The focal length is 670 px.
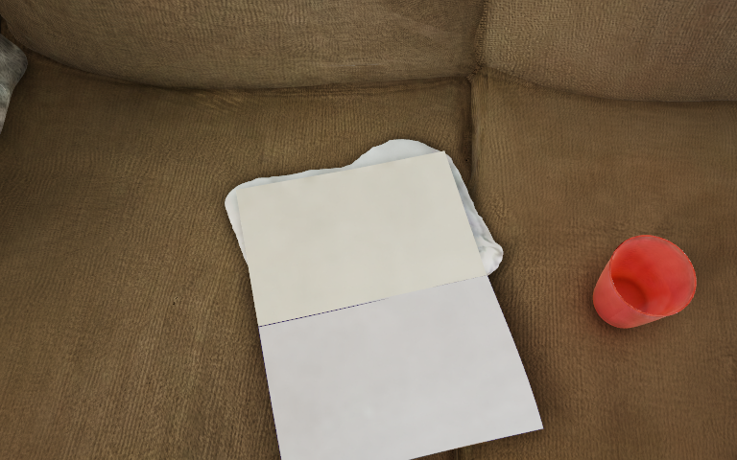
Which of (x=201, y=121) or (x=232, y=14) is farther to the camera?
(x=201, y=121)

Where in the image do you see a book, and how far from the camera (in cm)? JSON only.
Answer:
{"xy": [429, 338], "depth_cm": 62.0}

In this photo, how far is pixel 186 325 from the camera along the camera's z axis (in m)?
0.647

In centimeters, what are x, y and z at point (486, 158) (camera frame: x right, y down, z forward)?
(12.9, -7.9, 73.8)

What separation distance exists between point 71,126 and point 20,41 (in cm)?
12.7

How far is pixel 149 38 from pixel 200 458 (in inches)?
16.12

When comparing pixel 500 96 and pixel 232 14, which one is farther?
pixel 500 96

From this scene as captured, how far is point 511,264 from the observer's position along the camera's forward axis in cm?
68.4

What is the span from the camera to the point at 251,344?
0.645 m

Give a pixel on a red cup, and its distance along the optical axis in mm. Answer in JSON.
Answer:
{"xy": [664, 281], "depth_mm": 637}

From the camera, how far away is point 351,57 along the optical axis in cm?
72.4

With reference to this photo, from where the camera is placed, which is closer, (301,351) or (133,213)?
(301,351)

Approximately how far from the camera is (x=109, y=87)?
2.448 feet

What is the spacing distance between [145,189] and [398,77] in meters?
0.308

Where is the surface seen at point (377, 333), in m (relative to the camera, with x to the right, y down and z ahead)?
(0.008, 0.096, 0.625)

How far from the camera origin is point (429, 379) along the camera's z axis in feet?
1.965

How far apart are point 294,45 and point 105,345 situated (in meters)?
0.352

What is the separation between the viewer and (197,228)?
68.9 centimetres

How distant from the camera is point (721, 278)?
0.683 m
